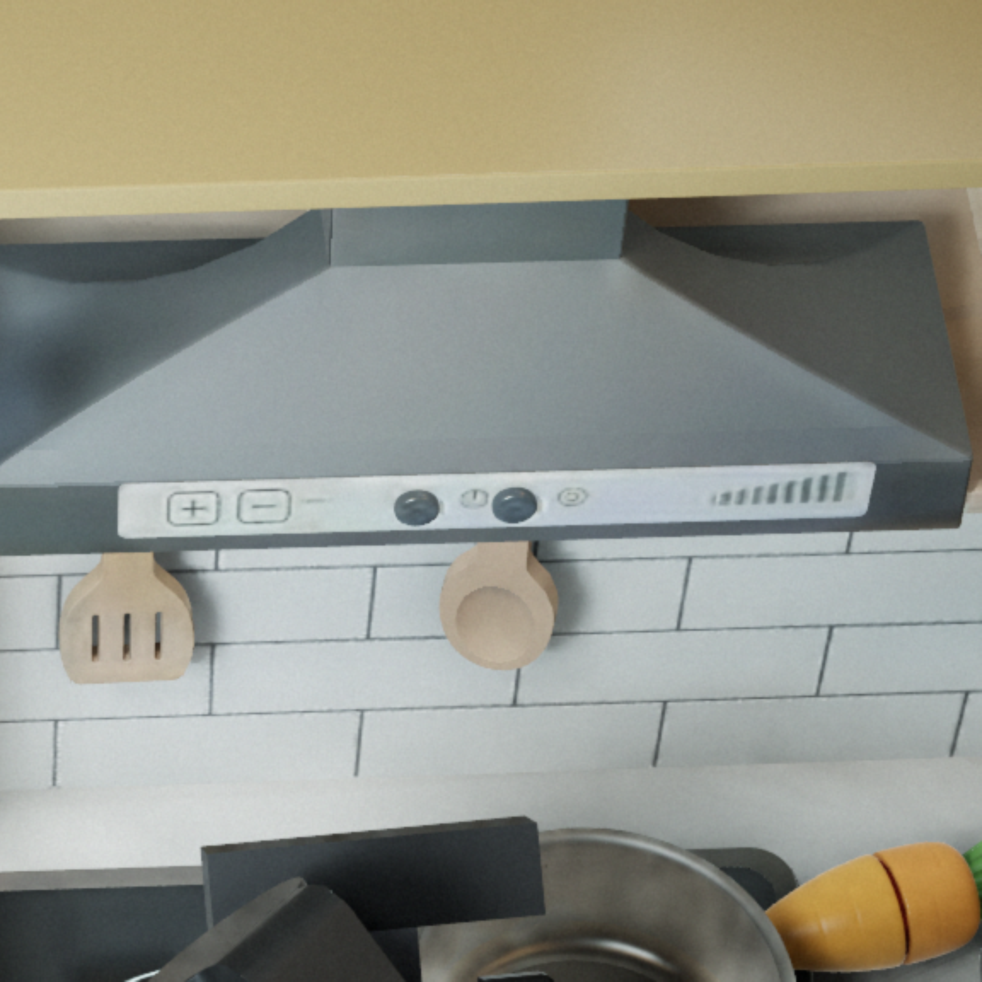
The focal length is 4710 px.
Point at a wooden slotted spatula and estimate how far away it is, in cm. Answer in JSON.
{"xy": [123, 592], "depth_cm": 143.6}
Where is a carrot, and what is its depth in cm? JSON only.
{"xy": [817, 921], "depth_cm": 148.3}
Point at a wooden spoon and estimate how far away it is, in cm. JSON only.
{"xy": [490, 578], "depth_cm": 144.1}
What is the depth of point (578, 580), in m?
1.479
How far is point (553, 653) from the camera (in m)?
1.507
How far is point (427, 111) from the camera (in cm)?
119.4
